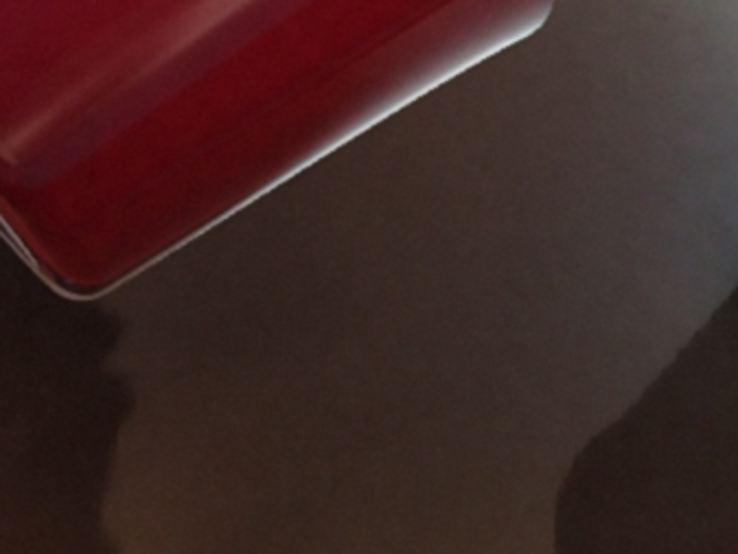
distance from camera to point <587, 220>:
40.0 cm
point <213, 498> depth estimate:
34.9 cm
point <408, 397> depth value:
36.6 cm
est. distance point <706, 40> to point <272, 198>:
15.8 cm
estimated 3D distance, point <213, 498> to point <408, 397>:
5.9 cm
distance camera to point <82, 460>:
35.5 cm
